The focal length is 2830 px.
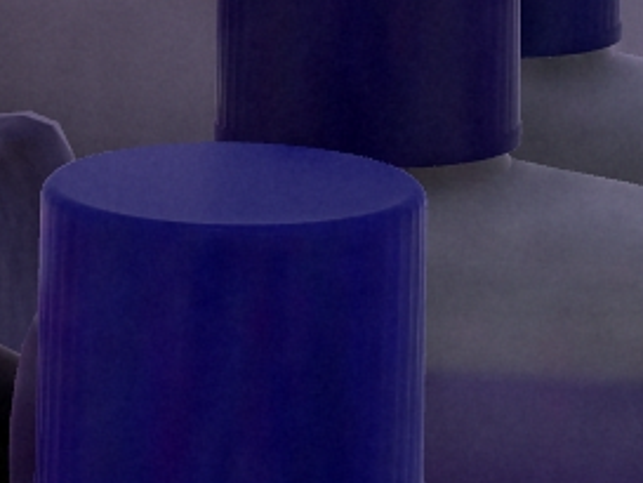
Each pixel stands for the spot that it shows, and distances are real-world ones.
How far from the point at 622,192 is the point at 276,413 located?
10.8 cm

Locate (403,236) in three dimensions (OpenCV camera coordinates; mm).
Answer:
(8, 0, 269)

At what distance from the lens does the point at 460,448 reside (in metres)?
0.34

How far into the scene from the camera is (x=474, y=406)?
1.114 feet

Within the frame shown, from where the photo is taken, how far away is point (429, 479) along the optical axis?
1.123 feet

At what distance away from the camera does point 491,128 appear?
0.35 meters

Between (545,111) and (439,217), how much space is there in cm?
6.6

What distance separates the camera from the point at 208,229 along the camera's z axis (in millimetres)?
259

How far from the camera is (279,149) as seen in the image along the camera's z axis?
0.29 m

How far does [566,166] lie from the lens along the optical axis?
40.2 centimetres

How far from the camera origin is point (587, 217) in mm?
345

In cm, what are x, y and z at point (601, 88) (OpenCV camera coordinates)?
(4.0, -2.2, 40.7)

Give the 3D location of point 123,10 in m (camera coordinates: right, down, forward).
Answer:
(-0.046, -0.053, 0.657)

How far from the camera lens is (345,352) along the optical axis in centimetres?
26.5
